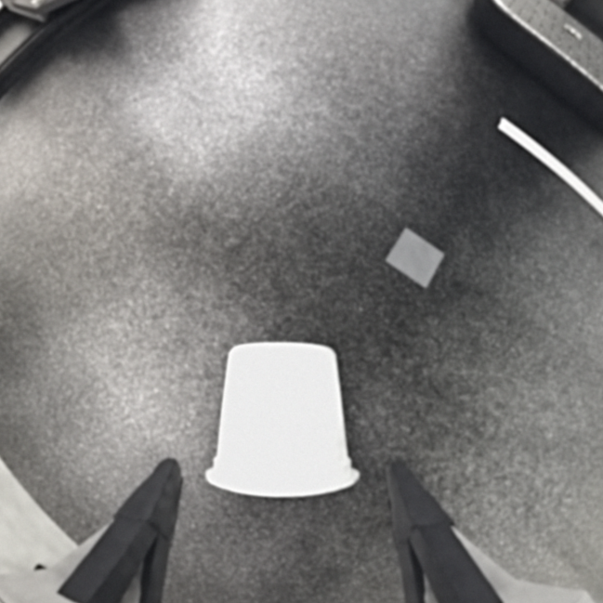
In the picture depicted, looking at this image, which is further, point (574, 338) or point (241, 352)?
point (574, 338)

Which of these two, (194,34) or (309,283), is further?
(194,34)

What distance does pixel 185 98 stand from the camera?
0.155 metres

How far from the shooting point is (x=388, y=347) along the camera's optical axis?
139 millimetres

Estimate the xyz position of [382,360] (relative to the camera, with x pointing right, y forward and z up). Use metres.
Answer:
(0.034, 0.138, -0.026)

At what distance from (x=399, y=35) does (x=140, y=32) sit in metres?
0.187

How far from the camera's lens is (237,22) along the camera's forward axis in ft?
0.543

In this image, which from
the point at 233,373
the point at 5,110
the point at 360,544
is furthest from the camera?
the point at 5,110

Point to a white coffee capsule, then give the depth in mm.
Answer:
(284, 407), 95 mm

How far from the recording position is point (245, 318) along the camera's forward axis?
139mm

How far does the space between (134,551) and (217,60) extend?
23.3 centimetres

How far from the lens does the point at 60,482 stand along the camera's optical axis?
125 millimetres

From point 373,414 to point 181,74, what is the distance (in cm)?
20.9

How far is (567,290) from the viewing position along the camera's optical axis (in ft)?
0.471

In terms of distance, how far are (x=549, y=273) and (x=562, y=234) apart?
2.8 cm

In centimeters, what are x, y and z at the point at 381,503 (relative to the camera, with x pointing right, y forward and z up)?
(3.4, 12.9, -9.1)

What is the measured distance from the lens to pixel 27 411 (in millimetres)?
129

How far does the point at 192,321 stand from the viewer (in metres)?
0.139
